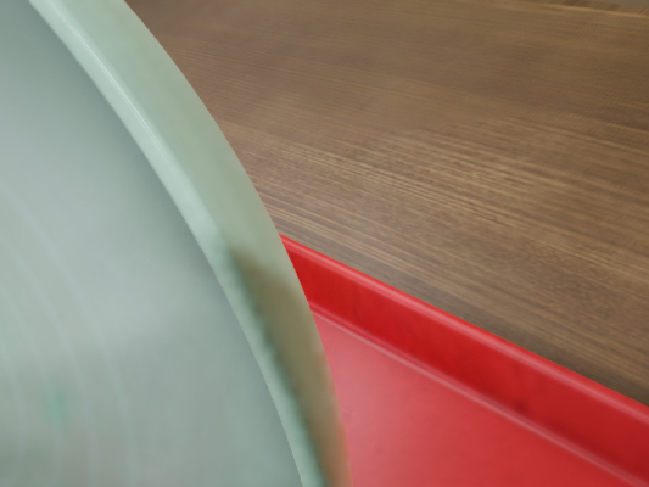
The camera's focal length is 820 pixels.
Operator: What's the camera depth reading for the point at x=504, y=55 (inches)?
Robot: about 17.8 inches
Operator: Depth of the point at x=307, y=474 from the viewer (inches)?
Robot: about 2.9 inches
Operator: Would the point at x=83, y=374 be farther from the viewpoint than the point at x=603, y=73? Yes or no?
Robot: no
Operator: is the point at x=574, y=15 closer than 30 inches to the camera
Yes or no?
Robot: yes
